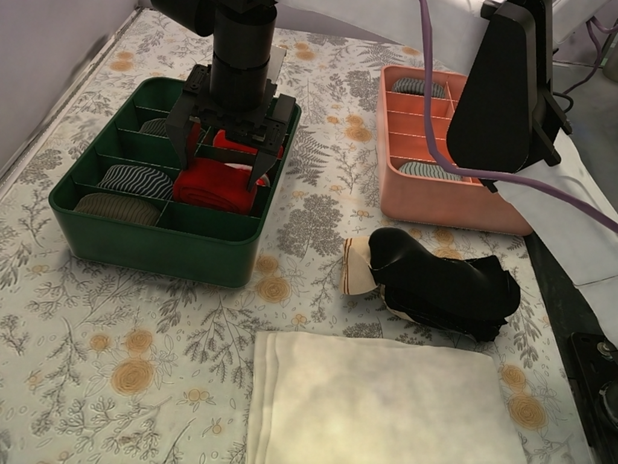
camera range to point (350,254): 58.0 centimetres.
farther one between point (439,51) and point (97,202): Point (97,202).
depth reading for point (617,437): 52.3 centimetres.
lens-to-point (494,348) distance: 59.8 centimetres.
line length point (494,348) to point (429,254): 13.0 centimetres.
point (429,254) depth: 60.0 centimetres.
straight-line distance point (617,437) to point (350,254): 32.2 centimetres.
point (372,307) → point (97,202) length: 34.1 centimetres.
